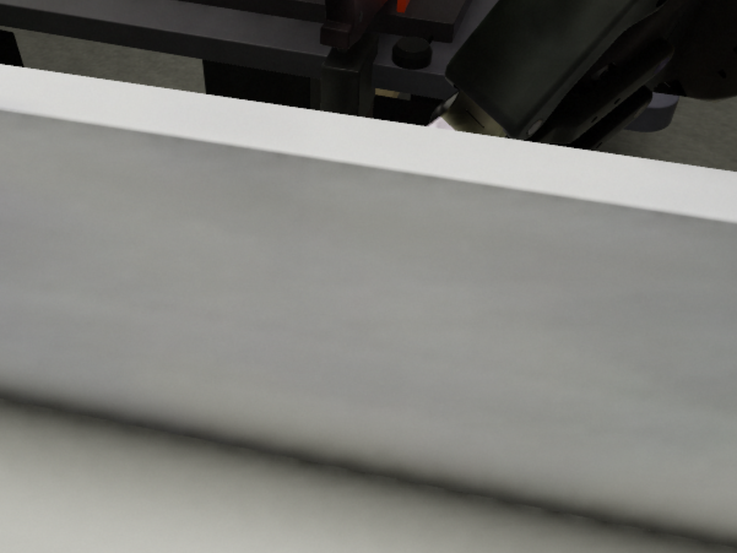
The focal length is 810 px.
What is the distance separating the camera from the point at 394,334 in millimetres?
192

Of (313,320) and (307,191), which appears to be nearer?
(307,191)

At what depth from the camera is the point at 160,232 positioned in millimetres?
185

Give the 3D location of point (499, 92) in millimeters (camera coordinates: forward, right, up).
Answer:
(204, 33, 46)

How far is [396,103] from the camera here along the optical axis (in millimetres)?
1423

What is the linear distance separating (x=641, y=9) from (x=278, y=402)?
13.5 cm

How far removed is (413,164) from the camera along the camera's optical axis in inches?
6.34

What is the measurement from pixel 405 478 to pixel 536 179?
108 millimetres

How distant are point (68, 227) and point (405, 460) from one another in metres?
0.108

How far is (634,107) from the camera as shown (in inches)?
9.96

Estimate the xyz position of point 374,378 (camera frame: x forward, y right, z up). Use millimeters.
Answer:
(204, 2, -26)

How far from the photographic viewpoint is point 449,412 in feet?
0.680

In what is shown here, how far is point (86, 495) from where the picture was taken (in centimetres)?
22.2

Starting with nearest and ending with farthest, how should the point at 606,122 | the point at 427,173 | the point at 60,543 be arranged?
1. the point at 427,173
2. the point at 60,543
3. the point at 606,122

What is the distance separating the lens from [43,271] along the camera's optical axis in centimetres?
20.2

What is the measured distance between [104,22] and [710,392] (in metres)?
0.430

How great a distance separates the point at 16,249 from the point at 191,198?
54 millimetres

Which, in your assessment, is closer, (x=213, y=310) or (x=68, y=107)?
(x=68, y=107)

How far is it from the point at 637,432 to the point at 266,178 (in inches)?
4.27

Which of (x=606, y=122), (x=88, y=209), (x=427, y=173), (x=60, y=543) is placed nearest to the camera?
(x=427, y=173)

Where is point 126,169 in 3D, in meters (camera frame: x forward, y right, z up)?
(0.174, -0.052, 0.023)

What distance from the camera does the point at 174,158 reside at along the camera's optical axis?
17.0 cm

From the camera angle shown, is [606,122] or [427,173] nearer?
[427,173]
